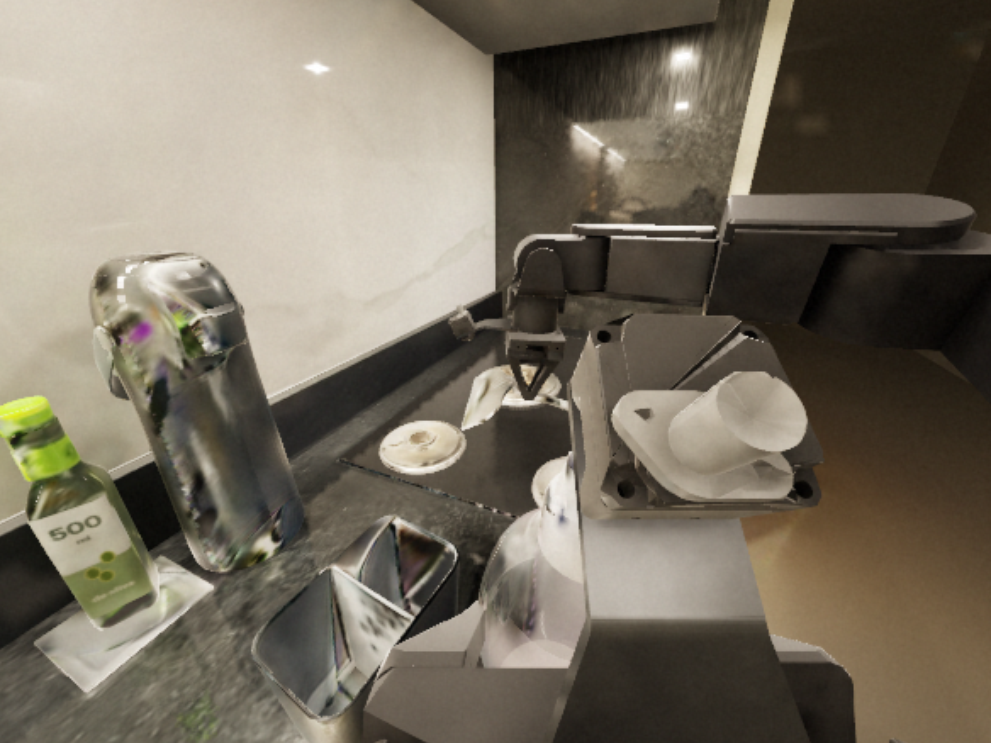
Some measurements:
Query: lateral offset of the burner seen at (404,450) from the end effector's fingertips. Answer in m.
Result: left 0.169 m
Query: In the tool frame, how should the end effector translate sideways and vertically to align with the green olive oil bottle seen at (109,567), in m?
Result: left 0.364 m and down 0.068 m
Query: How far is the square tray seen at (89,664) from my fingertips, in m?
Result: 0.430 m
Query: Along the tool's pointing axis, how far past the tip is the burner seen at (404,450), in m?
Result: 0.412 m
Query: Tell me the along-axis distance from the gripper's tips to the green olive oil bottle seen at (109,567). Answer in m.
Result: 0.173 m
